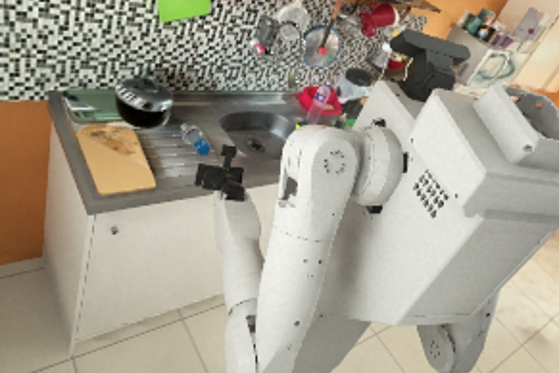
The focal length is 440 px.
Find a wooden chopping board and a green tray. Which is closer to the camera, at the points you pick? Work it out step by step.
Wooden chopping board: at (108, 166), depth ≈ 140.7 cm
Green tray: at (85, 102), depth ≈ 156.9 cm
Compare the depths: 140.7 < 156.9
Closer to the camera: wooden chopping board
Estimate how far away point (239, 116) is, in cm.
201.2
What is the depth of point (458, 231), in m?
0.645
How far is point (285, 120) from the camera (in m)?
2.118
